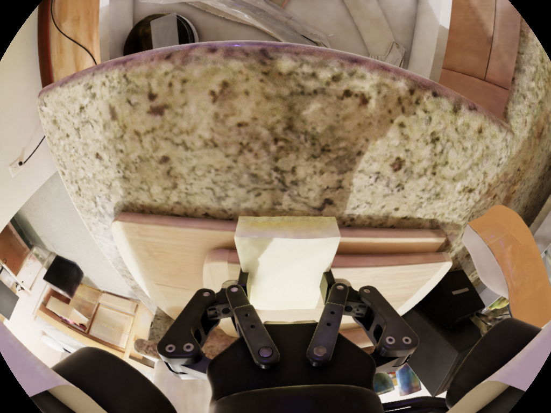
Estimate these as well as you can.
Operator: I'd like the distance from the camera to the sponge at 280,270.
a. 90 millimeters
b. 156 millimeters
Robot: b
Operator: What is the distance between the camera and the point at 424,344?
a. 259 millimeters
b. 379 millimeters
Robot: a
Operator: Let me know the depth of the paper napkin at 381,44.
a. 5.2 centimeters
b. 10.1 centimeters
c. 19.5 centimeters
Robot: c
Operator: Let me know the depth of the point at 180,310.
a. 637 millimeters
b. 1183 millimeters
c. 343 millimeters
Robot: c
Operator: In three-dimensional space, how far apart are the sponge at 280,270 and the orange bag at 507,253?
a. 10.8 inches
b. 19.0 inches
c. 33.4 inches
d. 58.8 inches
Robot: a
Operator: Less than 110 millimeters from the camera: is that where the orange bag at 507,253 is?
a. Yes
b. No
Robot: b
